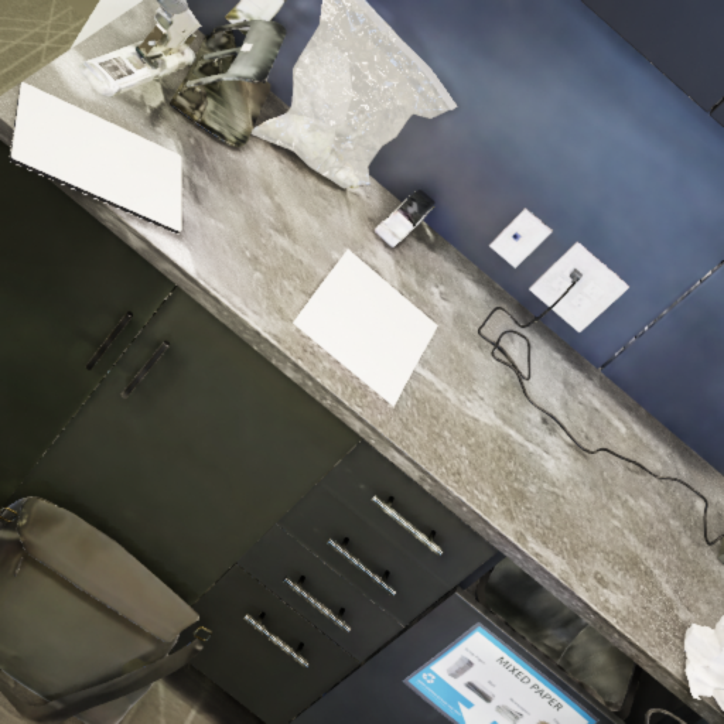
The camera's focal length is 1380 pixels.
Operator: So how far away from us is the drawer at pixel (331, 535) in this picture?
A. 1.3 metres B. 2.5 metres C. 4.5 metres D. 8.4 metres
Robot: B
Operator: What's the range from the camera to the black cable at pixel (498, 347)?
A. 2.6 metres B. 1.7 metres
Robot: A
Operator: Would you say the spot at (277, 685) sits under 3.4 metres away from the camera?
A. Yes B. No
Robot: A
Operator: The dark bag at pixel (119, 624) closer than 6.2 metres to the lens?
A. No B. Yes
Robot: B
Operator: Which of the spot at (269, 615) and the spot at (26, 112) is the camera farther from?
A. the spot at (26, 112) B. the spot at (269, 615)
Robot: B
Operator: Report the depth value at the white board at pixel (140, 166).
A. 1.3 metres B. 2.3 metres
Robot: B
